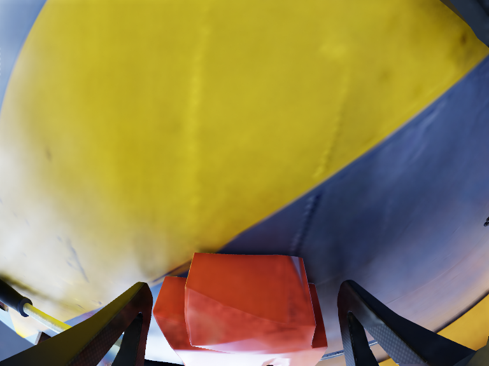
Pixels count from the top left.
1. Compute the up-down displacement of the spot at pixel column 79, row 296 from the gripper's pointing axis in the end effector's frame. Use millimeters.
37 millimeters down
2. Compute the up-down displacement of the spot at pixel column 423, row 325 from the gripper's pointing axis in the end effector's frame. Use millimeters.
203 millimeters down
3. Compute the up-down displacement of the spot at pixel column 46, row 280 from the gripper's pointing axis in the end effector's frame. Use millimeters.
27 millimeters down
